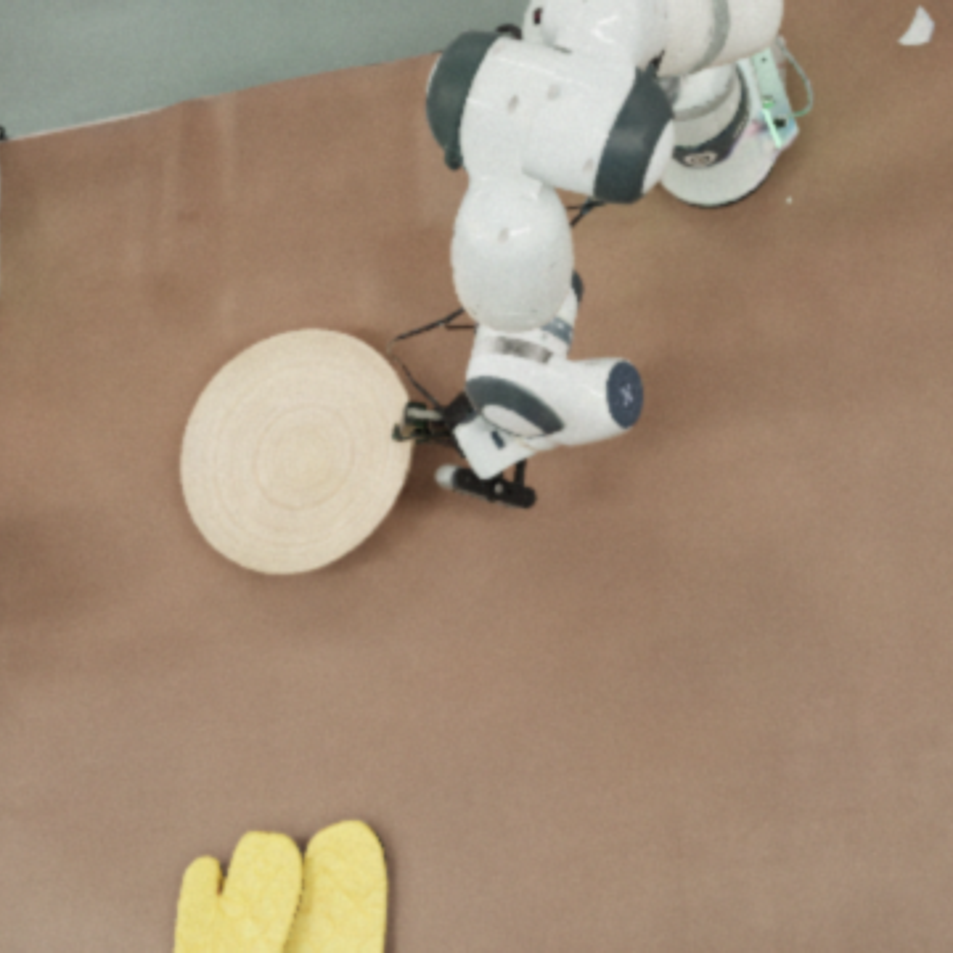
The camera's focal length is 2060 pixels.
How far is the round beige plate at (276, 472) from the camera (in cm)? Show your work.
Real size ≈ 29.8 cm
Edge pixels: (208, 539), (386, 361)
Size in pixels = √((386 − 208)² + (539 − 361)²) = 252 px
Depth = focal length × real size / size in pixels = 2060 × 29.8 / 252 = 243.6 cm
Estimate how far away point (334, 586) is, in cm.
241.4
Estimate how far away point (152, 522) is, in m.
2.523
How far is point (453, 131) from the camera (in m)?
1.757
